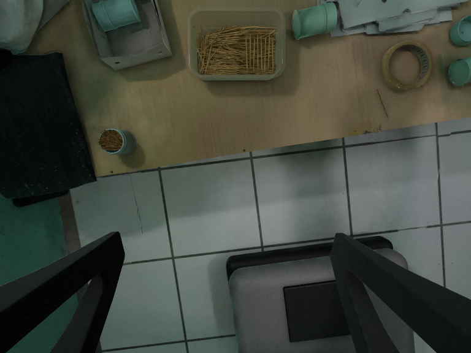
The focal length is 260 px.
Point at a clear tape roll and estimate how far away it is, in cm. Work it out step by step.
Location: (388, 78)
Opposite edges: (395, 44), (416, 88)
Apparent size = sqrt((416 - 395)^2 + (88 - 44)^2) = 49 px
True size ≈ 9.3 cm
Depth = focal length * true size / apparent size = 260 * 9.3 / 49 = 49.3 cm
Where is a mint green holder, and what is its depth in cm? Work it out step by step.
Location: (322, 22)
Opposite edges: (292, 25), (337, 15)
Apparent size = sqrt((337 - 292)^2 + (25 - 15)^2) = 46 px
True size ≈ 8.0 cm
Depth = focal length * true size / apparent size = 260 * 8.0 / 46 = 45.2 cm
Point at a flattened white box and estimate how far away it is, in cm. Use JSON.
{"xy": [371, 28], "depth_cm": 50.8}
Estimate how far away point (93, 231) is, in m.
0.840
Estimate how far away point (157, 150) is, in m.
0.534
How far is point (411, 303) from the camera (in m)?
0.065
